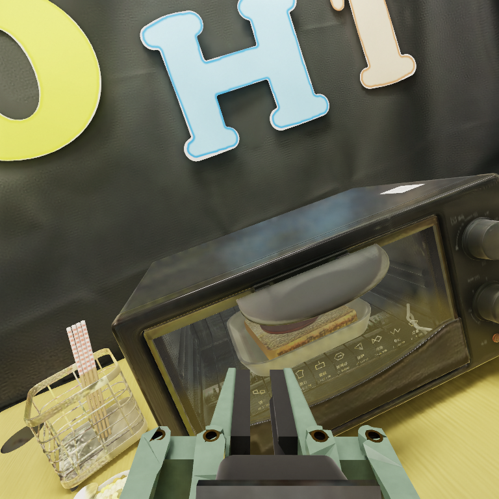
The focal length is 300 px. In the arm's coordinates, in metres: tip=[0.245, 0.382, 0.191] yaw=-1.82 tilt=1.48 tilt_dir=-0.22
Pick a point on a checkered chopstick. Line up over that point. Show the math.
Checkered chopstick: at (79, 329)
Going straight down, the gripper lands: below the image
Error right in the image ≈ -0.274 m
Error up in the image ≈ 0.259 m
Image right, in the arm's axes = (cos(yaw), sin(yaw)) = (cos(-1.82), sin(-1.82)) = (-0.247, -0.969)
Image up, in the arm's axes = (-sin(yaw), cos(yaw)) = (0.969, -0.247)
Move = error right × image right + error up × image up = -0.274 × (-0.247, -0.969) + 0.259 × (0.969, -0.247) = (0.319, 0.202) m
Goal = tip + move = (0.245, 0.382) + (0.319, 0.202) = (0.564, 0.584) m
Length of the move = √(0.319² + 0.202²) = 0.378 m
Already lined up (within 0.02 m)? 0.378 ≥ 0.02, so no
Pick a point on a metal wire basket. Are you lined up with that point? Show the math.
Metal wire basket: at (87, 446)
Going straight down, the gripper lands: below the image
Error right in the image ≈ -0.277 m
Error up in the image ≈ 0.178 m
Image right, in the arm's axes = (cos(yaw), sin(yaw)) = (cos(-1.82), sin(-1.82)) = (-0.247, -0.969)
Image up, in the arm's axes = (-sin(yaw), cos(yaw)) = (0.969, -0.247)
Move = error right × image right + error up × image up = -0.277 × (-0.247, -0.969) + 0.178 × (0.969, -0.247) = (0.241, 0.224) m
Goal = tip + move = (0.245, 0.382) + (0.241, 0.224) = (0.486, 0.606) m
Length of the move = √(0.241² + 0.224²) = 0.329 m
Lined up (within 0.02 m)? 0.329 ≥ 0.02, so no
